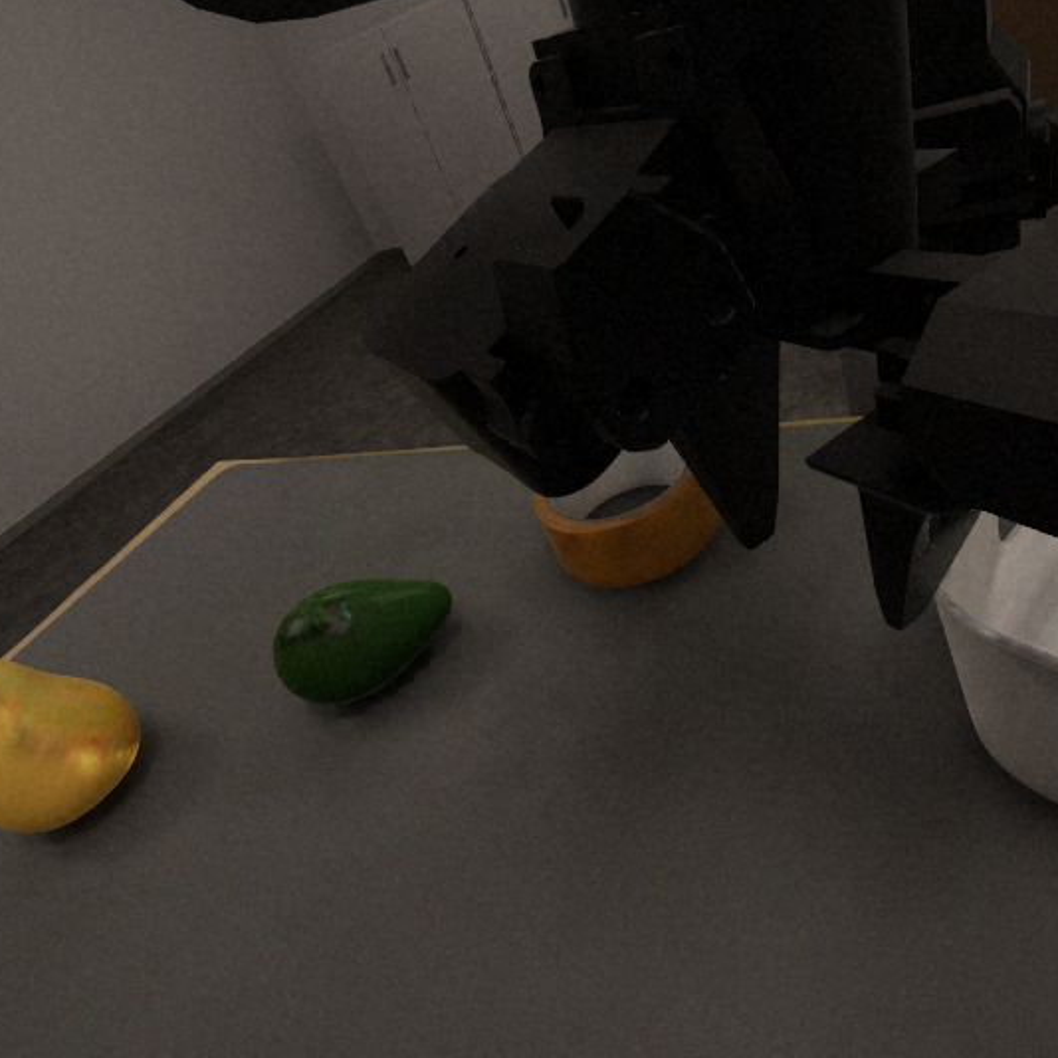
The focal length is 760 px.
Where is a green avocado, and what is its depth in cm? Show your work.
Pixel: (337, 654)
Edge pixels: (281, 683), (435, 580)
Size in pixels = sqrt((435 - 281)^2 + (683 - 580)^2) = 185 px
Actual size: about 8.8 cm
Distance from the camera = focal length * actual size / size in pixels = 760 * 8.8 / 185 = 36.2 cm
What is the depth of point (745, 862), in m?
0.263
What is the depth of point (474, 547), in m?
0.473
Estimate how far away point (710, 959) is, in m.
0.243
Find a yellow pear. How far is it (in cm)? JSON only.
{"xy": [88, 728], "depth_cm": 37.7}
